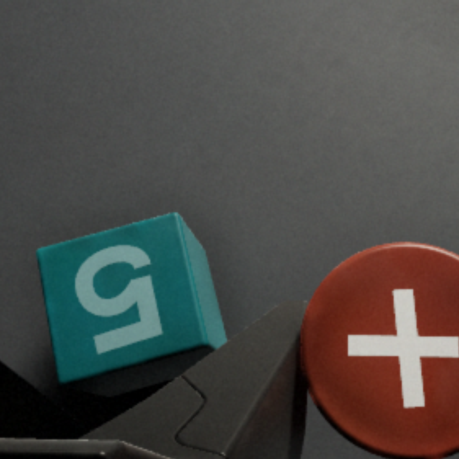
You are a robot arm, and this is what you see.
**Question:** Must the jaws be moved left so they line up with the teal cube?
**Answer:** Yes

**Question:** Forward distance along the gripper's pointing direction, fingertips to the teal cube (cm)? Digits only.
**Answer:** 2.5

